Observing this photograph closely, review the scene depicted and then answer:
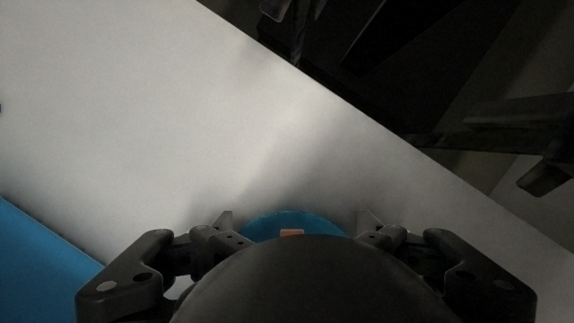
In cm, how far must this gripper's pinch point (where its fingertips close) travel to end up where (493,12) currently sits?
83.7

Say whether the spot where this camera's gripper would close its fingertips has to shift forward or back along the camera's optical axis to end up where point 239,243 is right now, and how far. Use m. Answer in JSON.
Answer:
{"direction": "back", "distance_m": 0.087}

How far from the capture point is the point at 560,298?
19.3cm

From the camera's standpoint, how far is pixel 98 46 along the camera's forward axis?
176 mm

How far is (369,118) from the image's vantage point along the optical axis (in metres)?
0.181

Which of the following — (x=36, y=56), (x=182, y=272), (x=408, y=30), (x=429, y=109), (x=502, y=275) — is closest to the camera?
(x=502, y=275)

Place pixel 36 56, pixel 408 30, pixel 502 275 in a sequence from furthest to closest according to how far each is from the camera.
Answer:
pixel 408 30
pixel 36 56
pixel 502 275

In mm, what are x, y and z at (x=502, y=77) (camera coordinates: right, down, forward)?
(721, -280, 898)

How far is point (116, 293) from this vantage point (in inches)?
3.16

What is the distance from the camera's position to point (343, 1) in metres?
0.687

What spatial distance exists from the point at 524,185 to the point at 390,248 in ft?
0.354

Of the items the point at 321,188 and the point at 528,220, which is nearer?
the point at 321,188

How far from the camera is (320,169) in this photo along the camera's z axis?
7.24 inches

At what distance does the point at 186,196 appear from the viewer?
0.186 metres

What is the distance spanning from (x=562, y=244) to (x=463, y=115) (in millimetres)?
448

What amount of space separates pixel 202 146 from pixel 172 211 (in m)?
0.050

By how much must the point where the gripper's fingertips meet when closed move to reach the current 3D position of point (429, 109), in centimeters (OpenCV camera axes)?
(37.3, -18.2, 51.9)

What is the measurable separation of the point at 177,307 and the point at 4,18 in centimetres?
22.4

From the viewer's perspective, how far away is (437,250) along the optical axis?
12.6 cm

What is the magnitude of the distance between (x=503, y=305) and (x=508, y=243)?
143 mm

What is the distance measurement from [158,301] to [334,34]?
28.85 inches

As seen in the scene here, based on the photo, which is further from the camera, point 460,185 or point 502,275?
point 460,185

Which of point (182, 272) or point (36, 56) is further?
point (36, 56)

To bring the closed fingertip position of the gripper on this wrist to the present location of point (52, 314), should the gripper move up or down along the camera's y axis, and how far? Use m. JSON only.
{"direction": "down", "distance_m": 0.034}

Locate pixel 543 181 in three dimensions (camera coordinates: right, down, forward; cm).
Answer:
(14.7, 1.2, 15.4)

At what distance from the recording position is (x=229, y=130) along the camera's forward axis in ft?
0.595

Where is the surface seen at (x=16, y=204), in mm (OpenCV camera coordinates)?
(-188, 30, 187)
